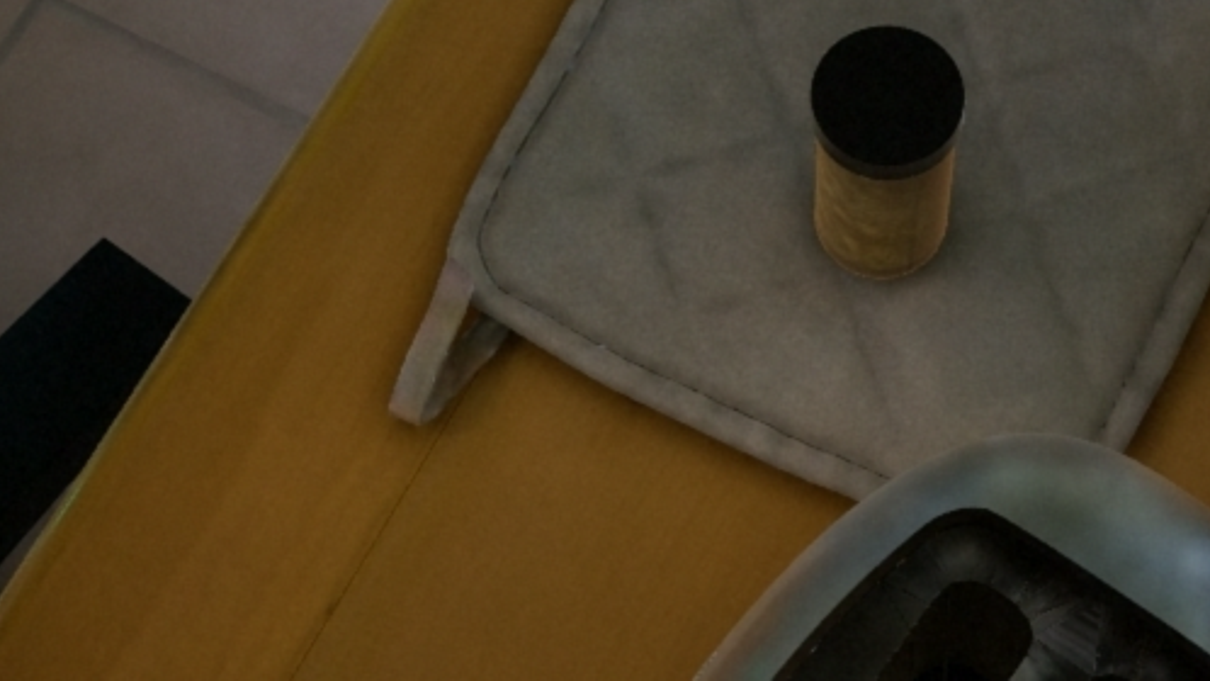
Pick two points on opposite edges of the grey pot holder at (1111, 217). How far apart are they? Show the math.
Physical span ~ 21.2 cm
Edges: (537, 66), (1185, 335)
Span in pixels = sqrt((1185 - 537)**2 + (335 - 66)**2) = 702 px
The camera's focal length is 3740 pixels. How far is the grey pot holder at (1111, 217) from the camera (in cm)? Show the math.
Depth = focal length * physical span / span in pixels = 3740 * 21.2 / 702 = 112.9 cm
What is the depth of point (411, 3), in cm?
115.5
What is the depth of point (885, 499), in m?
0.910
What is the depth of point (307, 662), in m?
1.059
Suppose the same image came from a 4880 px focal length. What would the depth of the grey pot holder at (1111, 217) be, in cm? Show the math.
Depth = focal length * physical span / span in pixels = 4880 * 21.2 / 702 = 147.4 cm
